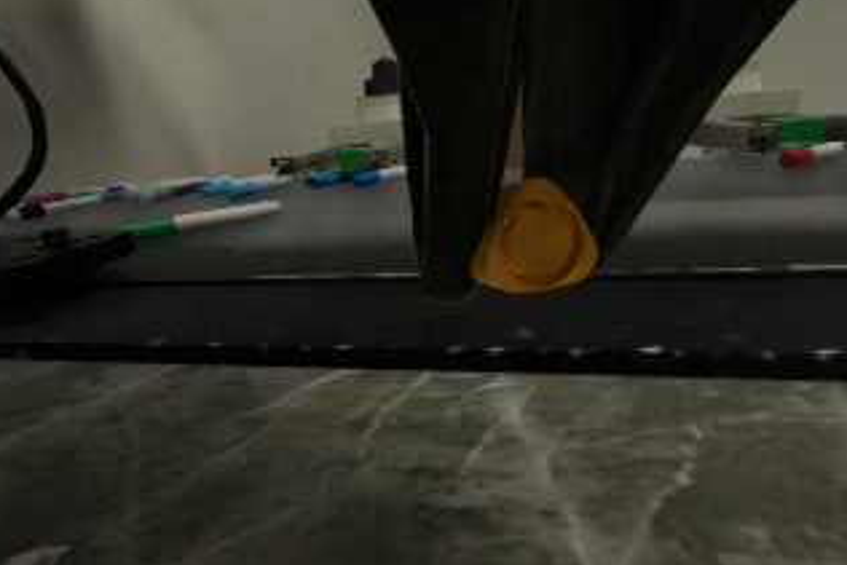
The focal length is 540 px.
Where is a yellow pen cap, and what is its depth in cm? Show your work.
Pixel: (510, 261)
Endpoints: (490, 221), (594, 264)
Apparent span = sqrt((594 - 490)^2 + (264 - 221)^2) = 113 px
Real span ≈ 1.2 cm
Distance from the camera = focal length * real span / apparent span = 540 * 1.2 / 113 = 5.7 cm
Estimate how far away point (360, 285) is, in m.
0.208
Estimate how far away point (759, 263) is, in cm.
18.7
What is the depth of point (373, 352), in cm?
14.8
